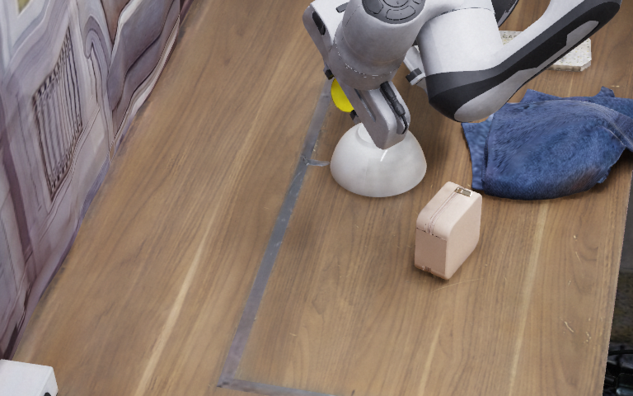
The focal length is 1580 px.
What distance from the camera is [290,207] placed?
2.237 m

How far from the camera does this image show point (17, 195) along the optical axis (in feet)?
6.398

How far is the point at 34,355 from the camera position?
6.656 ft

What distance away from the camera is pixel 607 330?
6.683 feet

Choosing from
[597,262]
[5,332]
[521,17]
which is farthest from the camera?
[521,17]

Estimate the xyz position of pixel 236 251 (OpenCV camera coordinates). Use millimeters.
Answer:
(-109, 73, 2170)

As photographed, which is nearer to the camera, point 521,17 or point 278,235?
point 278,235

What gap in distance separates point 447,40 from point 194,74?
0.766 m

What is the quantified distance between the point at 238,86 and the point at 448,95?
0.723m

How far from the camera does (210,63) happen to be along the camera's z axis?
2507mm

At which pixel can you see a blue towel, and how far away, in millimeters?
(521, 159), 2233 millimeters

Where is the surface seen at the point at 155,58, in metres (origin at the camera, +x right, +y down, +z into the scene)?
(-0.247, -0.213, 2.419)

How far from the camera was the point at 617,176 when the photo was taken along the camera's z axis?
227.1 centimetres

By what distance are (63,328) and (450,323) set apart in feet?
1.653

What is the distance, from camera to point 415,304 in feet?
6.829

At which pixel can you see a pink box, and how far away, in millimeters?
[460,214], 2066 millimeters

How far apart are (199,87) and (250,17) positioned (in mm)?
205

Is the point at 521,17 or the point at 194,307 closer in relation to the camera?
the point at 194,307

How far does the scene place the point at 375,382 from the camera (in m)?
1.978
